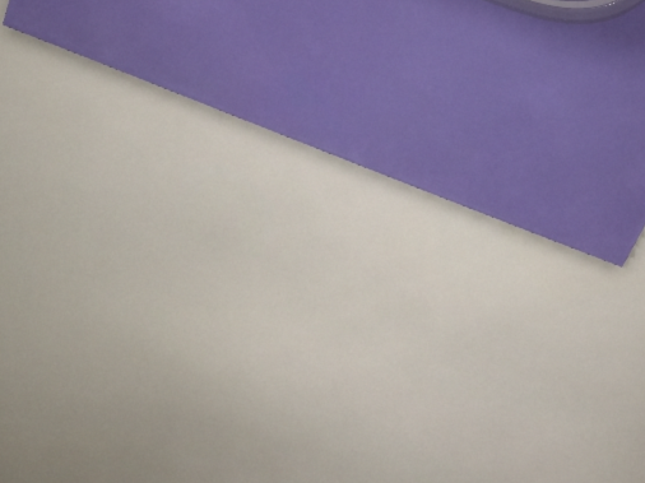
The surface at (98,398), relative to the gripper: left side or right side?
Left

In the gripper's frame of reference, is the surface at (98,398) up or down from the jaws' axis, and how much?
Down 8.3 inches

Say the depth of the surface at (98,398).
Around 17.1 inches

